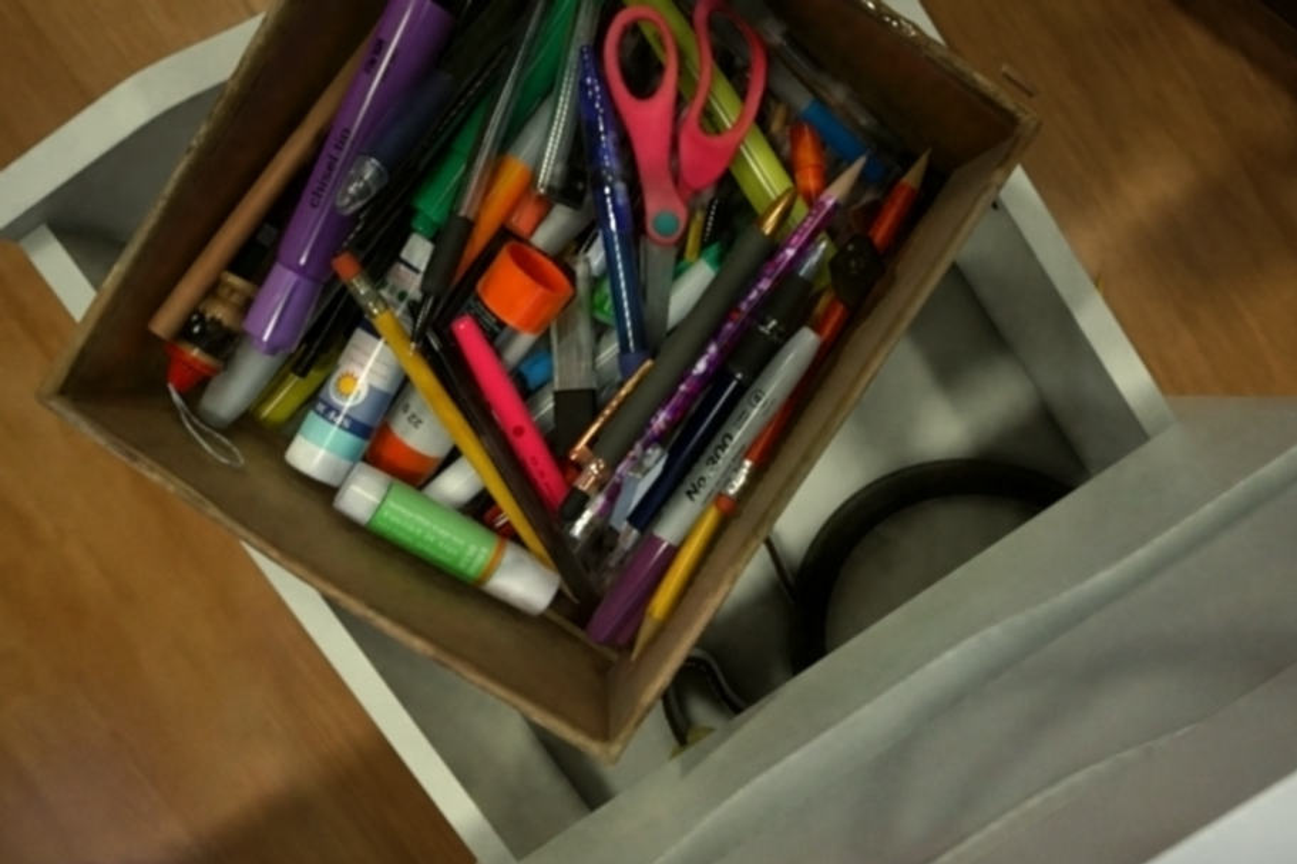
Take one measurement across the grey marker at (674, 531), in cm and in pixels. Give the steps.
Actual size ~ 13.2 cm
Edges: (599, 645), (810, 329)
Apparent size = sqrt((810 - 599)**2 + (645 - 329)**2) = 380 px
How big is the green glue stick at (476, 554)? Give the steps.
Actual size ~ 5.6 cm
Edges: (411, 519), (553, 596)
Apparent size = sqrt((553 - 411)**2 + (596 - 519)**2) = 162 px
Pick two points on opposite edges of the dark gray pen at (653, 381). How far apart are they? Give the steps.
Actual size ~ 13.1 cm
Edges: (558, 505), (797, 198)
Apparent size = sqrt((797 - 558)**2 + (505 - 198)**2) = 389 px
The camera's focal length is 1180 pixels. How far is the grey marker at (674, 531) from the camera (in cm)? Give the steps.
Distance from the camera = focal length * actual size / apparent size = 1180 * 13.2 / 380 = 41.0 cm
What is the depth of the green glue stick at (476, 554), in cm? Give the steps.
Distance from the camera = focal length * actual size / apparent size = 1180 * 5.6 / 162 = 40.8 cm
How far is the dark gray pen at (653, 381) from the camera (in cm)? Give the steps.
Distance from the camera = focal length * actual size / apparent size = 1180 * 13.1 / 389 = 39.7 cm
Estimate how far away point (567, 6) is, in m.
0.383
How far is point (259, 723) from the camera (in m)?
0.929
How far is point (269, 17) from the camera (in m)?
0.333
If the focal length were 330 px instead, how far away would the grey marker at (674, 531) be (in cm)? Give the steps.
Distance from the camera = focal length * actual size / apparent size = 330 * 13.2 / 380 = 11.5 cm
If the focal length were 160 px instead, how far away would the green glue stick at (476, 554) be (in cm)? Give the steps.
Distance from the camera = focal length * actual size / apparent size = 160 * 5.6 / 162 = 5.5 cm
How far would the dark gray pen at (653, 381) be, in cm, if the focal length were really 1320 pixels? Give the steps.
Distance from the camera = focal length * actual size / apparent size = 1320 * 13.1 / 389 = 44.5 cm
